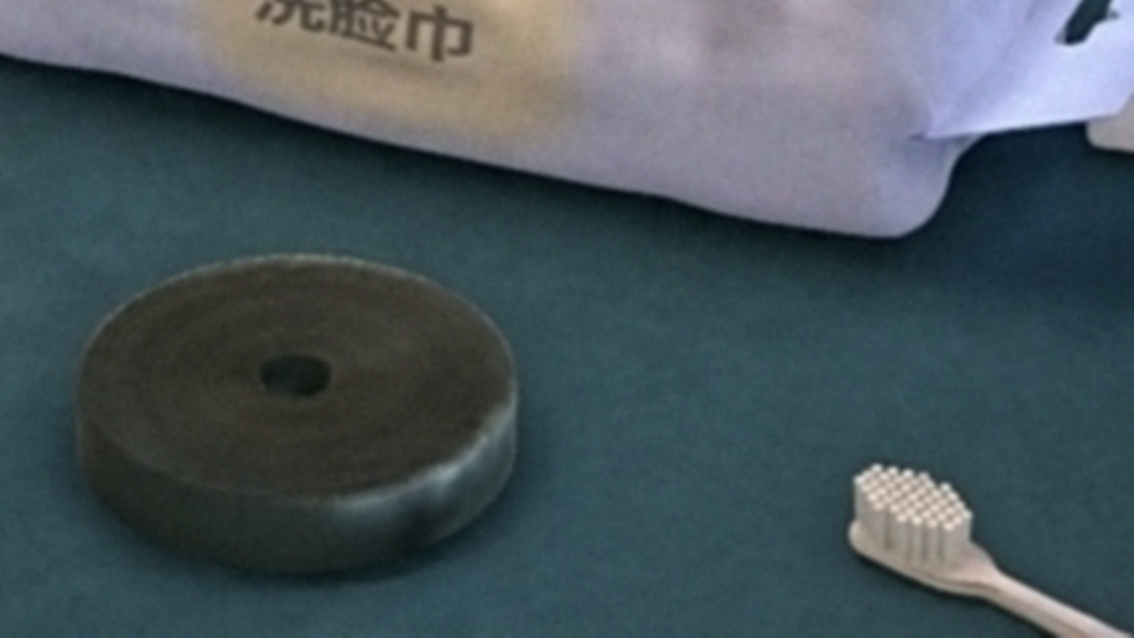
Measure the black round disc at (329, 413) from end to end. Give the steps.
True size: about 8.6 cm
Opposite edges: (77, 413), (514, 413)
Size in pixels = 514 - 77 = 437 px
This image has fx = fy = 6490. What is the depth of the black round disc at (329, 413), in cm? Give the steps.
Distance from the camera = focal length * true size / size in pixels = 6490 * 8.6 / 437 = 127.7 cm
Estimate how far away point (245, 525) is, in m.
1.249
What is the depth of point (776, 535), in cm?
126.3
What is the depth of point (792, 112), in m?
1.330
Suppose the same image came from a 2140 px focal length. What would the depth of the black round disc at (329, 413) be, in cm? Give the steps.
Distance from the camera = focal length * true size / size in pixels = 2140 * 8.6 / 437 = 42.1 cm
